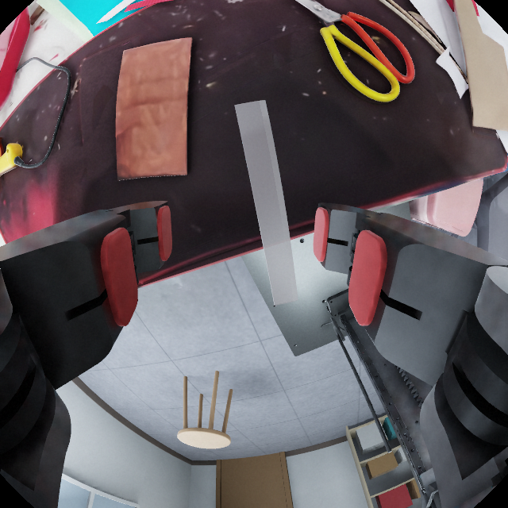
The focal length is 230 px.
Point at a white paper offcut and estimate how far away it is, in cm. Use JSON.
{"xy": [460, 95], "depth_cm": 15.9}
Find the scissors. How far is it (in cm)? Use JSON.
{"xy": [329, 29], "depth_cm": 13.9}
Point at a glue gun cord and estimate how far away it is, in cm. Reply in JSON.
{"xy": [63, 108], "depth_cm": 15.3}
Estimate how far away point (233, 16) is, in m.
0.139
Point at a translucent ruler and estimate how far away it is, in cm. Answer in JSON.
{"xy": [276, 265], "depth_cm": 23.6}
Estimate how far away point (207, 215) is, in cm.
21.6
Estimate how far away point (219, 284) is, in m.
1.107
